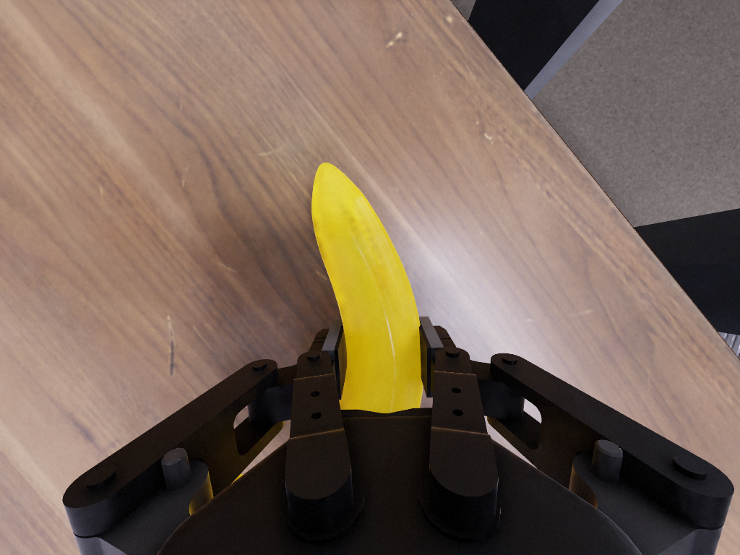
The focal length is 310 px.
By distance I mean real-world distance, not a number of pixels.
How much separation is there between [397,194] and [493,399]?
0.132m

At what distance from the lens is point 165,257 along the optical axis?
0.195m

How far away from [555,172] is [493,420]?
162 mm

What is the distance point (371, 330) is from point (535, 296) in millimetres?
123

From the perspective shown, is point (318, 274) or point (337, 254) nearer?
point (337, 254)

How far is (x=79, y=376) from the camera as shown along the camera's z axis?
196 mm

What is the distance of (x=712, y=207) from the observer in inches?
41.49

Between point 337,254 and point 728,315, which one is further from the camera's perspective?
point 728,315

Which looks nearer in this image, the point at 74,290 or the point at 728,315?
the point at 74,290

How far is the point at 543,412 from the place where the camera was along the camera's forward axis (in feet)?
0.285

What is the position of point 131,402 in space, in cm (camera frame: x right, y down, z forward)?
(-15.2, 7.9, 19.6)

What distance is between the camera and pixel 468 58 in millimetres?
192

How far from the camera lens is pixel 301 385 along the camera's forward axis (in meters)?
0.087

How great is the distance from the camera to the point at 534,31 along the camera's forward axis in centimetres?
40.6

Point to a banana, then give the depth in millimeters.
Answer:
(389, 354), 128 millimeters

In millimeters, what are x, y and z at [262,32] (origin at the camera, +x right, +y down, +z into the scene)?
(-67, -154, 193)

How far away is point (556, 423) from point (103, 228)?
256 millimetres

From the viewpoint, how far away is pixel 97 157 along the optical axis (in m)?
0.194
